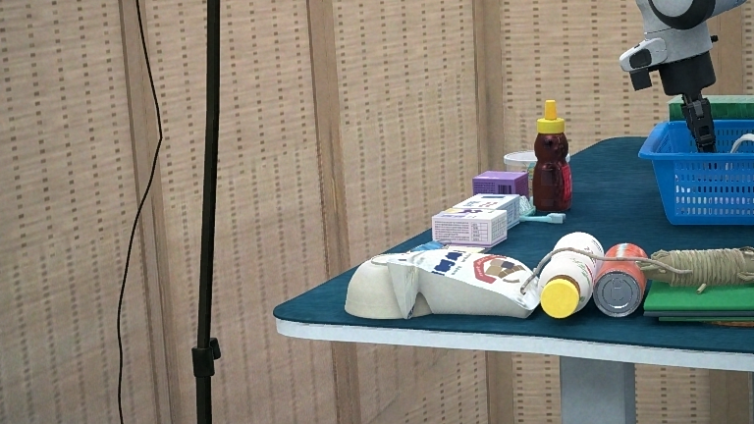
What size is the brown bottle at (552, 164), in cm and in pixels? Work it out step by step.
Actual span ≈ 11.5 cm
Edges: (552, 133), (552, 211)
Apparent span = 211 − 133 = 78 px
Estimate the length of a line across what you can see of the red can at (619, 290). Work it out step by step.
Actual span ≈ 6.4 cm
Edges: (619, 261), (619, 317)
Apparent span = 317 − 261 = 56 px
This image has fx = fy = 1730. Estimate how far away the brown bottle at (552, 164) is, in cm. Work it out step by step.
Distance = focal length × actual span ÷ apparent span = 1730 × 11.5 ÷ 78 = 255.1 cm
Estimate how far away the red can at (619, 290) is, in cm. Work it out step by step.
Distance = focal length × actual span ÷ apparent span = 1730 × 6.4 ÷ 56 = 197.7 cm
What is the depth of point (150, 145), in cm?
284.9
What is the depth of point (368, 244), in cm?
337.6
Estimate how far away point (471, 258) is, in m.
1.998
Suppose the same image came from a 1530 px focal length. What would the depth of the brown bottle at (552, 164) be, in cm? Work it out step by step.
Distance = focal length × actual span ÷ apparent span = 1530 × 11.5 ÷ 78 = 225.6 cm
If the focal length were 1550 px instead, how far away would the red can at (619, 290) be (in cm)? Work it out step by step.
Distance = focal length × actual span ÷ apparent span = 1550 × 6.4 ÷ 56 = 177.1 cm
